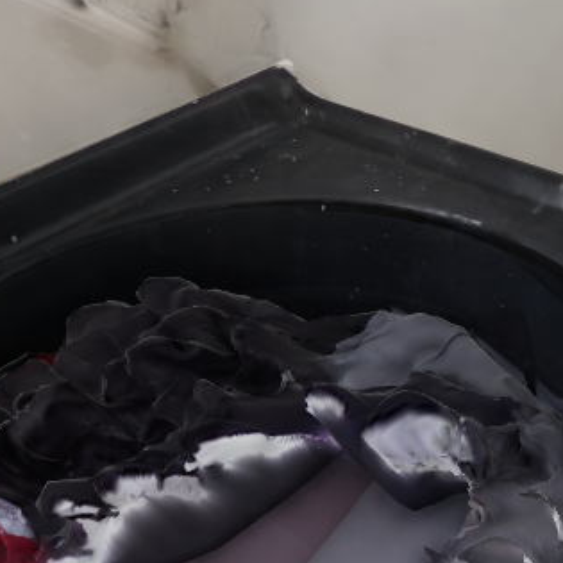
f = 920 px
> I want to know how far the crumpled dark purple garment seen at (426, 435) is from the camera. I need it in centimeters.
44.8cm
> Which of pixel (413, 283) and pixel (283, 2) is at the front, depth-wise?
pixel (413, 283)
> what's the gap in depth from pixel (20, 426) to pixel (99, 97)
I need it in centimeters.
17.7cm
